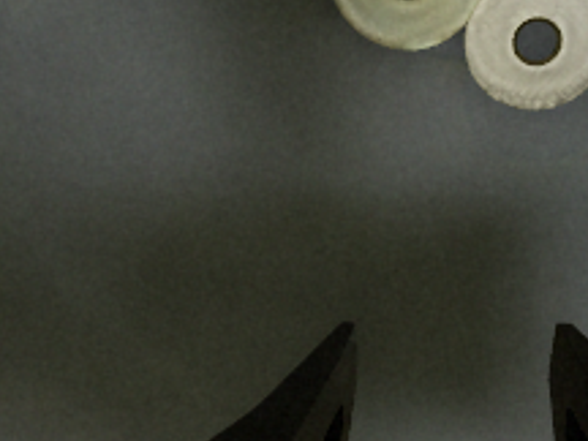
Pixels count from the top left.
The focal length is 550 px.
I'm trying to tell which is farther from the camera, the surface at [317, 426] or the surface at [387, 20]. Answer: the surface at [387, 20]
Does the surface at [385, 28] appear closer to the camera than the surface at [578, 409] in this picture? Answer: nope
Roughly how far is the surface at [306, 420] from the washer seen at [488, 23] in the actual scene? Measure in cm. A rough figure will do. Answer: around 8 centimeters
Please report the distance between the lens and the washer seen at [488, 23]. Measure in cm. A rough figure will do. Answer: around 10 centimeters
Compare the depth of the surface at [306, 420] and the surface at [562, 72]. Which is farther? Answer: the surface at [562, 72]
